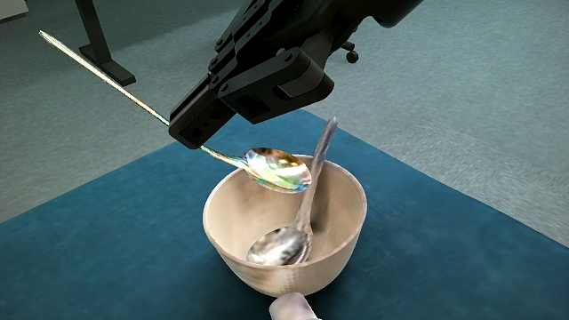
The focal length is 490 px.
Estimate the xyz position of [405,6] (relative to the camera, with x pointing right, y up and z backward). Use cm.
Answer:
(5.8, 7.4, -23.4)

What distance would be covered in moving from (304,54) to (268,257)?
0.204 metres

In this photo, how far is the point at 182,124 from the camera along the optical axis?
277 mm

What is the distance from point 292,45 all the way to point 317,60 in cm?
2.6

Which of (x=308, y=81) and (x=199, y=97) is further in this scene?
(x=199, y=97)

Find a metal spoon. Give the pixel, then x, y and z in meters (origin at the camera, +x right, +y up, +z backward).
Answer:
(285, 171), at (0.001, -0.008, -0.343)

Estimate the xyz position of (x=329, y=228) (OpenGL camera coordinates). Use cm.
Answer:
(3.6, -5.5, -39.1)

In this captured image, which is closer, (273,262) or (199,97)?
(199,97)

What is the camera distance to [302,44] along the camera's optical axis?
238mm

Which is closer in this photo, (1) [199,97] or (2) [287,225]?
(1) [199,97]

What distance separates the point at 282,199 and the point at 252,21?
0.177 meters

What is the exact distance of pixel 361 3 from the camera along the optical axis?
0.730 ft

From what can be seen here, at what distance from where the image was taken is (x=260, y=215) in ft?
1.317

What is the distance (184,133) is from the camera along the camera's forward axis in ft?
0.901

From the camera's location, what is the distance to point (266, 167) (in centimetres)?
33.9

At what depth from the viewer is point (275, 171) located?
34.0 centimetres

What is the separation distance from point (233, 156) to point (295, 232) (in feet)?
0.335

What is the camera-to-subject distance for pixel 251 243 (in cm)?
39.0
